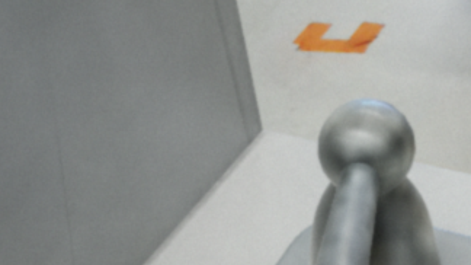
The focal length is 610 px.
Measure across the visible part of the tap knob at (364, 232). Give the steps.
True span ≈ 2.3 cm
Endpoints: (311, 232), (434, 232)
Apparent span = 434 − 311 = 123 px
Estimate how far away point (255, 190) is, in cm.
19.2
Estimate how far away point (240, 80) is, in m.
0.20
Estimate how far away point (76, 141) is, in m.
0.14
